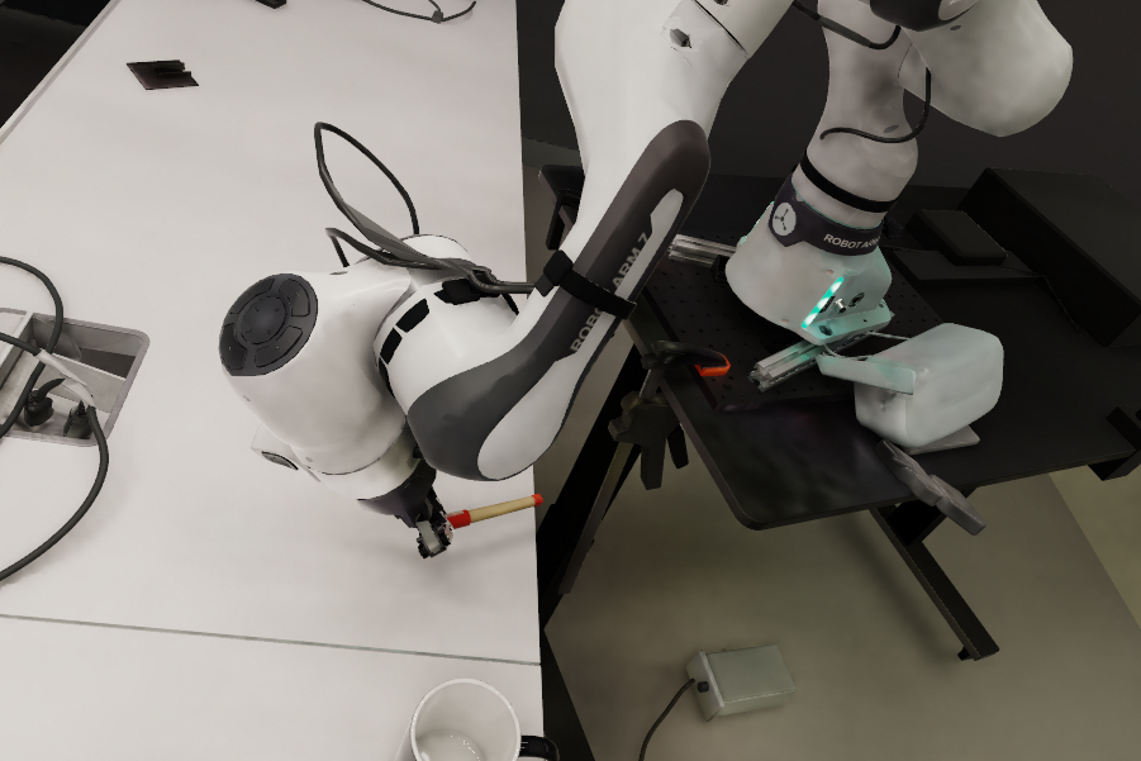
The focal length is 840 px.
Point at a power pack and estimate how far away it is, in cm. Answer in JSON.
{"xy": [745, 690], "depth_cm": 158.2}
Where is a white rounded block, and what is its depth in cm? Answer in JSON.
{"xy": [951, 367], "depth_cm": 92.0}
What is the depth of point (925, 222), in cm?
134.6
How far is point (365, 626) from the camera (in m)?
0.745
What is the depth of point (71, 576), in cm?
69.8
